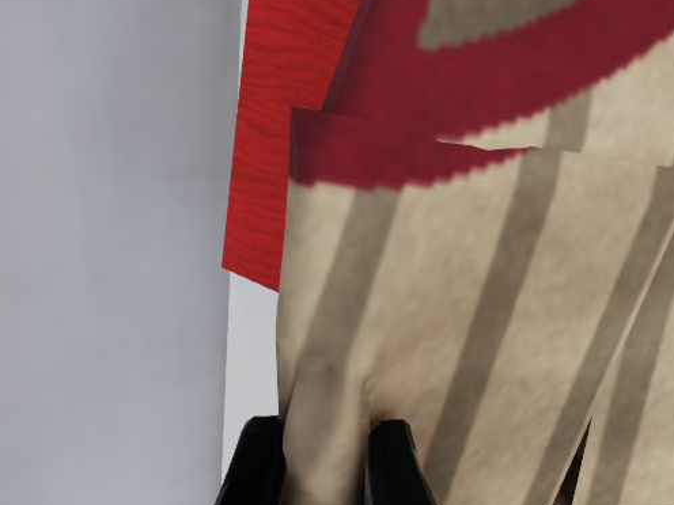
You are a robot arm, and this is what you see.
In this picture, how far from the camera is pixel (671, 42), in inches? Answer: 5.4 inches
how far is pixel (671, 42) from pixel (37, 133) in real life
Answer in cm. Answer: 29.6 centimetres
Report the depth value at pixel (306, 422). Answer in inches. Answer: 4.6 inches
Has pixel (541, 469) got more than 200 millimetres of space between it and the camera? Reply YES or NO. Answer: NO
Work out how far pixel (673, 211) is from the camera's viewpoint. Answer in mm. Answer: 144 millimetres
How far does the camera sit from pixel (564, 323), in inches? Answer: 5.8 inches
